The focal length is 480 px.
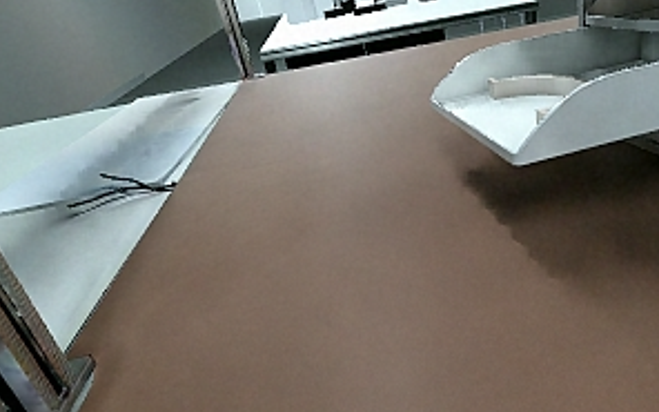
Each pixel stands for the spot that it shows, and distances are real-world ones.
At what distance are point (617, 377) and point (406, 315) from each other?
17.0cm

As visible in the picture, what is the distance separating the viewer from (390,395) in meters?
0.337

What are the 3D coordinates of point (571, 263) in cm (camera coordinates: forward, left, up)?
(39.5, -22.3, -5.3)

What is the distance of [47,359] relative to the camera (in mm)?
417

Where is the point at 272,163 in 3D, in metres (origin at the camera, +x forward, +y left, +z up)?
(0.808, 0.075, 0.071)

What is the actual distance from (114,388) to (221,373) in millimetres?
87

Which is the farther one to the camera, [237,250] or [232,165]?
[232,165]

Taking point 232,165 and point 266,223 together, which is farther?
point 232,165

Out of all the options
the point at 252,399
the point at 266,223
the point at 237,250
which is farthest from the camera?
the point at 266,223

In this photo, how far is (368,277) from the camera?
1.526ft

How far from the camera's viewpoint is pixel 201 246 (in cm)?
61.3

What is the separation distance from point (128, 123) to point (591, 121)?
3.870 ft

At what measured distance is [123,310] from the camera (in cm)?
53.2

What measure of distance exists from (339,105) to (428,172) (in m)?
0.446

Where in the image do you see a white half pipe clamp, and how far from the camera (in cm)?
(537, 85), 54.5 cm

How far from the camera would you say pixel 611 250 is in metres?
0.394

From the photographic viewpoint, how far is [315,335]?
416 mm

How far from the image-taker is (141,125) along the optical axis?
126.0 centimetres
